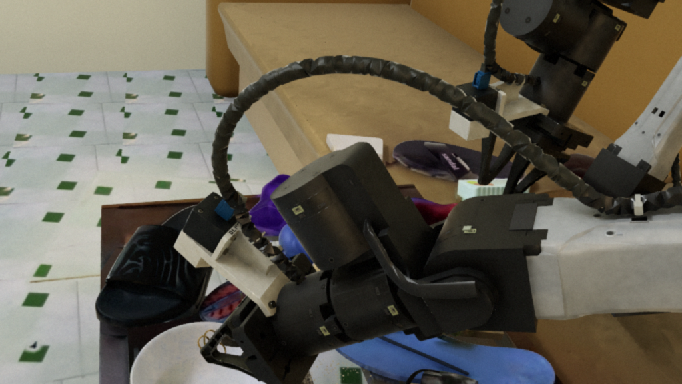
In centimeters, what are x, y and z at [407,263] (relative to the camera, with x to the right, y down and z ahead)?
(4.1, 4.4, 37.9)

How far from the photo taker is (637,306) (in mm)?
336

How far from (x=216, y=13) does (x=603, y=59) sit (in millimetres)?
1671

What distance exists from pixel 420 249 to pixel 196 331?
28.6 cm

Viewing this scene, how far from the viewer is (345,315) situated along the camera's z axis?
411 mm

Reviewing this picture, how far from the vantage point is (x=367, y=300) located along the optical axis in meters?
0.40

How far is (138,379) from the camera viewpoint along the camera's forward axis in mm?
539

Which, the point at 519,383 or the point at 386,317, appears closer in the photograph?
the point at 386,317

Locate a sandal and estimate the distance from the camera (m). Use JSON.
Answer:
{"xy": [437, 157], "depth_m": 1.154}

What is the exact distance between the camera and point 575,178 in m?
0.33

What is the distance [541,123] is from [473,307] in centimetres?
30.9

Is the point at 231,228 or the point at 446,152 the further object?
the point at 446,152

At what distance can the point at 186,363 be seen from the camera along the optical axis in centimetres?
59.1

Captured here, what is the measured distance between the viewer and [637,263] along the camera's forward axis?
1.065ft

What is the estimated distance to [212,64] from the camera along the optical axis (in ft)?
7.10

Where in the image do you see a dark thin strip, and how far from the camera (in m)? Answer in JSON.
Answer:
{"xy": [421, 353], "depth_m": 0.658}

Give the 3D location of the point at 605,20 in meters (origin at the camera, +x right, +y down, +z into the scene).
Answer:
(0.244, -0.159, 0.572)

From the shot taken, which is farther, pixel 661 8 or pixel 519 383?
pixel 661 8

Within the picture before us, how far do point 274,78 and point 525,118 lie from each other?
33.1 cm
